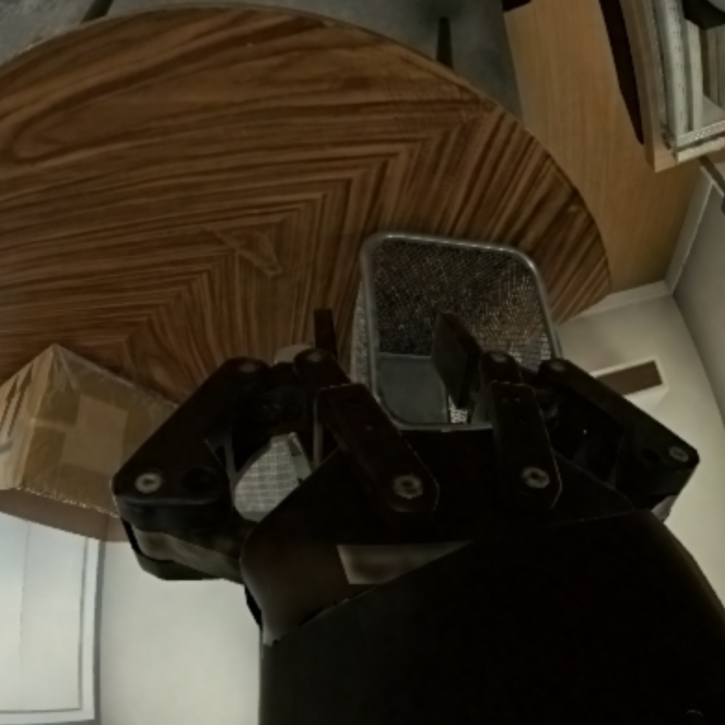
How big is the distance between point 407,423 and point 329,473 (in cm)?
8.7

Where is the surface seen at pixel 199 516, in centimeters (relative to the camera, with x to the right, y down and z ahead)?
(-2.9, 2.9, 7.5)

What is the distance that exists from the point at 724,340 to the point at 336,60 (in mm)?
2032

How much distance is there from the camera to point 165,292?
231mm

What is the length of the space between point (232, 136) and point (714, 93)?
1.628ft

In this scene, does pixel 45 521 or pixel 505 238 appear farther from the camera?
pixel 45 521

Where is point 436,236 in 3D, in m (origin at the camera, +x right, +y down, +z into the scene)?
(0.037, -0.062, 0.211)

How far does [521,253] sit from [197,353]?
21.7 centimetres

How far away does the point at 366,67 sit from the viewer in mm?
134

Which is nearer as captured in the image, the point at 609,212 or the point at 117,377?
the point at 117,377

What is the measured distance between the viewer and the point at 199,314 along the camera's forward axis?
252 mm

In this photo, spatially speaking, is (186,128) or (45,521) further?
(45,521)

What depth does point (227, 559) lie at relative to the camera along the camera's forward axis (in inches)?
2.88

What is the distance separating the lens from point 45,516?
39.0 cm

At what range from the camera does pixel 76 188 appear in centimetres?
15.9

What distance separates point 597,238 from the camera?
0.222 metres

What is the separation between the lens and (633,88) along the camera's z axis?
0.353m
